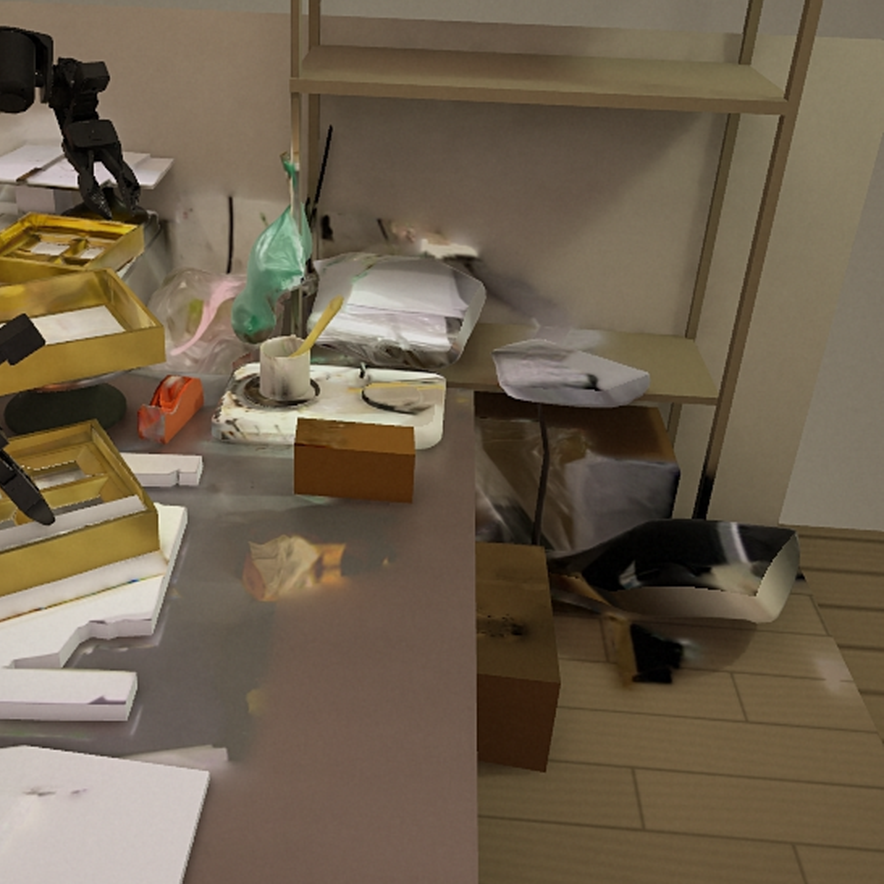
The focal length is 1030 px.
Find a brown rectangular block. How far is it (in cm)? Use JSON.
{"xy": [351, 458], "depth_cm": 142.5}
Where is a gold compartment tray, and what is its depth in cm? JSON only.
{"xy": [115, 505], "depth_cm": 125.3}
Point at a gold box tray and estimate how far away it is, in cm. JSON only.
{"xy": [70, 550], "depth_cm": 123.3}
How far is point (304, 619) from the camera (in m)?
1.227
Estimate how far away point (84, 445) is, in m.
1.452
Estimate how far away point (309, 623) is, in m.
1.222
